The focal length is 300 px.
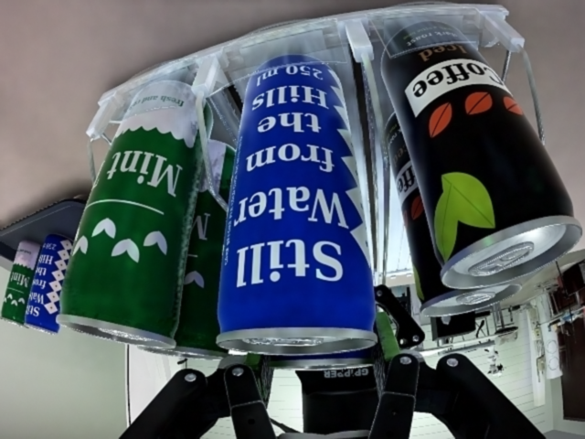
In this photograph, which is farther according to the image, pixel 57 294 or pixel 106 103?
pixel 57 294

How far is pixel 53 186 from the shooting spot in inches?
9.78

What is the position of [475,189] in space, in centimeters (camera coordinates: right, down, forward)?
(5.1, -0.8, 7.4)

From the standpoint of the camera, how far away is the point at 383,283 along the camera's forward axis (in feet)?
0.79

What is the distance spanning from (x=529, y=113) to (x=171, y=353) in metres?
0.30

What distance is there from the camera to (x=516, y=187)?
66mm

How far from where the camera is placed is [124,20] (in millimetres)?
123

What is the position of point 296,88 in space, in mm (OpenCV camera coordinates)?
(2, -55, 120)

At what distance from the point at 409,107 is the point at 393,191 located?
0.15m

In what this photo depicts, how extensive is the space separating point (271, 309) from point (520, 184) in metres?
0.07

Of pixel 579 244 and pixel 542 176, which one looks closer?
pixel 542 176

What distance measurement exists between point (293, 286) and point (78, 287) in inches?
3.03

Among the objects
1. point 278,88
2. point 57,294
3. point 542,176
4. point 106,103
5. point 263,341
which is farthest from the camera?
point 57,294

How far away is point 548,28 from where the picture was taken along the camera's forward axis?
113 mm

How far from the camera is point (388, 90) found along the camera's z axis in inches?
5.17

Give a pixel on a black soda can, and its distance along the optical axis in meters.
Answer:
(502, 223), 0.067 meters

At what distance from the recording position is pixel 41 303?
0.928ft

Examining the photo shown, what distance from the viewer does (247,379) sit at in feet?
0.34
